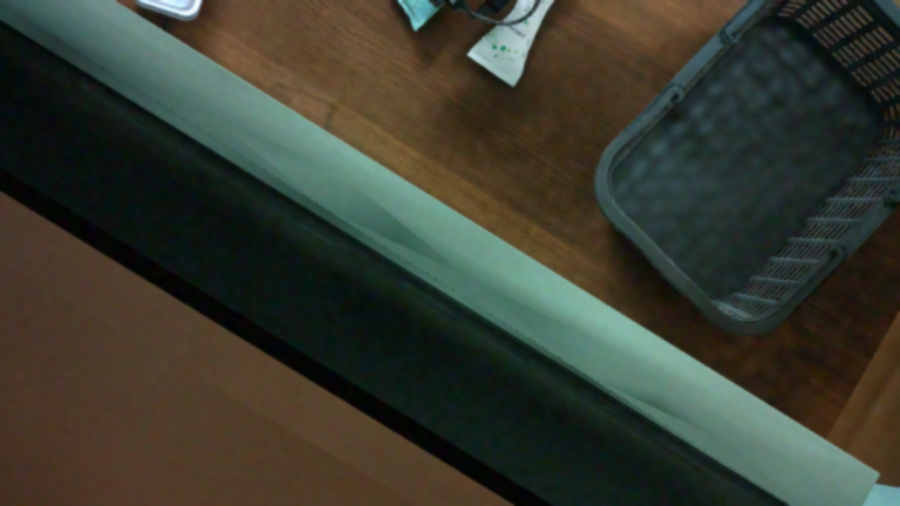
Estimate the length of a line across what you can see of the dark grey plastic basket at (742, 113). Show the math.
True span: about 30.5 cm
Edge pixels: (693, 55), (872, 232)
Apparent span = sqrt((872 - 693)^2 + (232 - 55)^2) = 252 px
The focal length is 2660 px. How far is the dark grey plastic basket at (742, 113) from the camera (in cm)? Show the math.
Depth = focal length * true span / apparent span = 2660 * 30.5 / 252 = 321.9 cm
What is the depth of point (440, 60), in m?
3.44
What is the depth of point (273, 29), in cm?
342.4
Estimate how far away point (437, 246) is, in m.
2.10
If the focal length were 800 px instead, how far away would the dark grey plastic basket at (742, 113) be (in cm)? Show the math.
Depth = focal length * true span / apparent span = 800 * 30.5 / 252 = 96.8 cm
